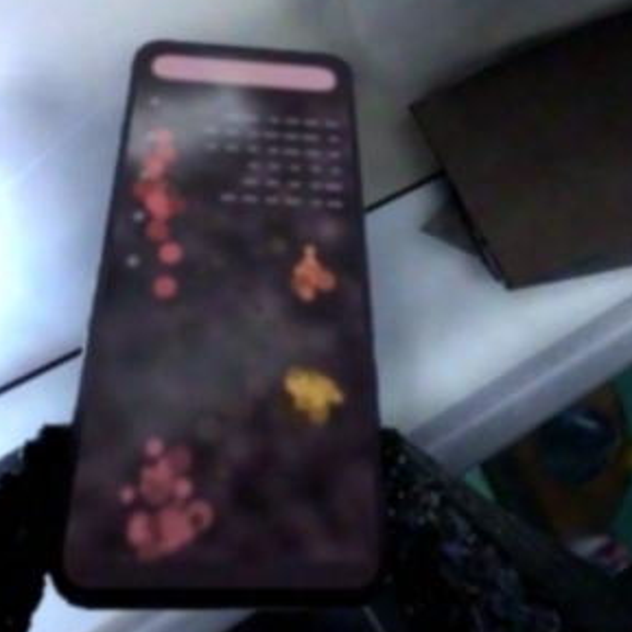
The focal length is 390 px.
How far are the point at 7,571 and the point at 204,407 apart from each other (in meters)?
0.048

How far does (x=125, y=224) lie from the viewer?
0.101 metres

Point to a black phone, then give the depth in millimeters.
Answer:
(200, 302), 99 millimeters

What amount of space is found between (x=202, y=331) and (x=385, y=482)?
0.057m

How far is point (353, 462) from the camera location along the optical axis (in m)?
0.097

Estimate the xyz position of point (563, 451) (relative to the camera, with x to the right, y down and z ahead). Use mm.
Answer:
(280, 161, 530)

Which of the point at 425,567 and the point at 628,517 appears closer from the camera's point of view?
the point at 425,567

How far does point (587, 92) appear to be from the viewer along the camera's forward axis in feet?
0.560

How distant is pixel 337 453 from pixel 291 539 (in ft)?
0.070

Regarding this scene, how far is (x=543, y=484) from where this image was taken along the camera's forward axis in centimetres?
53.8

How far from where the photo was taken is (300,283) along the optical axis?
0.108 m

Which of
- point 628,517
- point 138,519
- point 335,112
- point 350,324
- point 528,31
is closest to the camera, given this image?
point 138,519

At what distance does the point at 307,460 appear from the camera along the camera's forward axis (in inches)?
3.72

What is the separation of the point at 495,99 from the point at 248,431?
15.2 cm

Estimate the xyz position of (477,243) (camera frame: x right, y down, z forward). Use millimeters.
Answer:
(56, -27, 158)

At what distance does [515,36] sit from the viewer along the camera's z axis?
0.495 ft

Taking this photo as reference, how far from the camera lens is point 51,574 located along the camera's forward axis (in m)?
0.075

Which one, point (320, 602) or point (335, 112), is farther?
point (335, 112)
